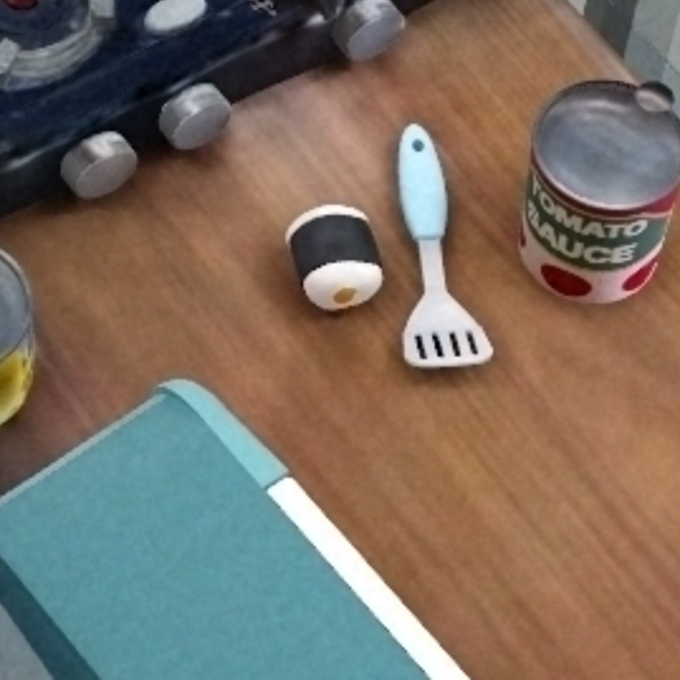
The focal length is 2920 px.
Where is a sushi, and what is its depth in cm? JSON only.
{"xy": [342, 246], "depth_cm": 116.4}
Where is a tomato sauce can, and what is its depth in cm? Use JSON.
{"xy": [607, 228], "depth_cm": 115.8}
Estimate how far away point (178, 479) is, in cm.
96.0
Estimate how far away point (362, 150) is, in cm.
123.3
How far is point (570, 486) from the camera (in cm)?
115.6
